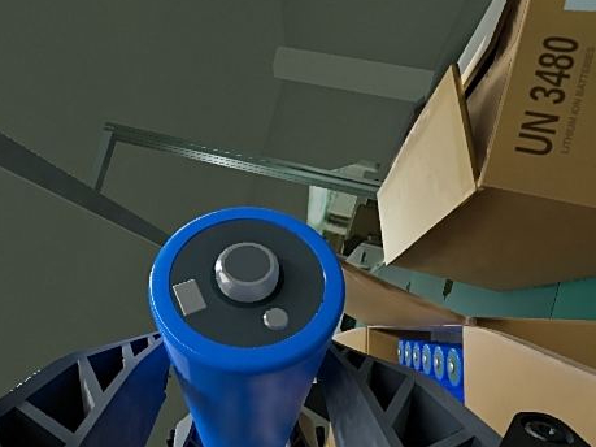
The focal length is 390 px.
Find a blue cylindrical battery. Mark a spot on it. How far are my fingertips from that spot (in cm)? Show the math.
Where the fingertips would meet: at (249, 336), depth ≈ 11.9 cm
Blue cylindrical battery: at (218, 293), depth ≈ 7.7 cm
Forward = object depth − fingertip depth = 7.7 − 11.9 = -4.2 cm
Right of the fingertips ≈ -0.7 cm
Down from the fingertips ≈ -1.4 cm
Distance = √(forward² + right² + down²) = √((-4.2)² + (-0.7)² + (-1.4)²) = 4.5 cm
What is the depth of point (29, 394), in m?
0.069
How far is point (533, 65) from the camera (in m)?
0.359
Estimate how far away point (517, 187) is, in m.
0.350
